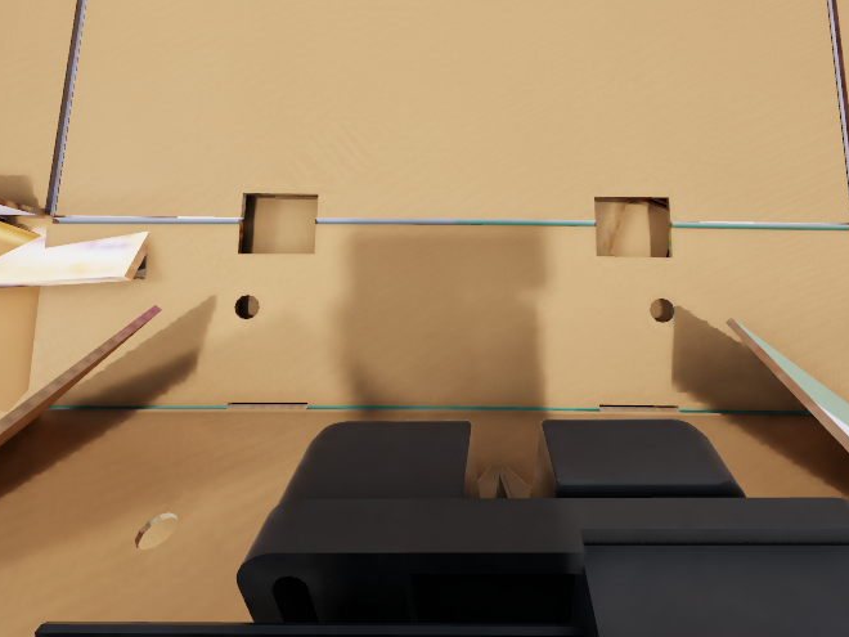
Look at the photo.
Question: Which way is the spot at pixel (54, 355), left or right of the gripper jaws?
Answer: left

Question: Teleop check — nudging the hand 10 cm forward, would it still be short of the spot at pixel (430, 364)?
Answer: no

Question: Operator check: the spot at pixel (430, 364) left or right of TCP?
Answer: left

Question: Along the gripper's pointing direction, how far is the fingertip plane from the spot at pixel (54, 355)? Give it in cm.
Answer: 4.3 cm

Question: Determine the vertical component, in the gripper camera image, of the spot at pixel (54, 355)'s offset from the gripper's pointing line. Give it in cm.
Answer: up by 2.1 cm

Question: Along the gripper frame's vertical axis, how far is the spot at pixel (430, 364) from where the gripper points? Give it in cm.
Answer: up by 1.7 cm

